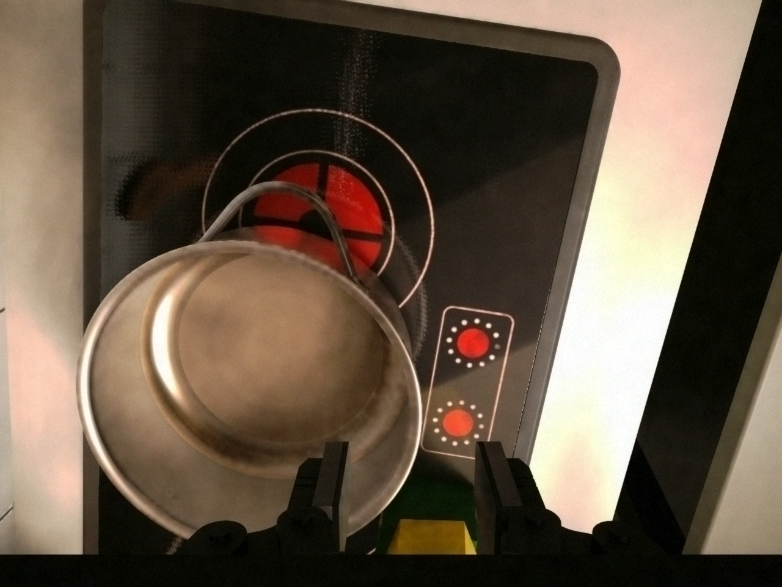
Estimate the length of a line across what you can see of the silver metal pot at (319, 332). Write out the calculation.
Real span ~ 12.3 cm
Edges: (119, 492), (392, 295)
Span in pixels = sqrt((392 - 119)**2 + (492 - 295)**2) = 337 px
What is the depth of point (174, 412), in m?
0.31
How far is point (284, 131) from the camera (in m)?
0.27
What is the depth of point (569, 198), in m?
0.27
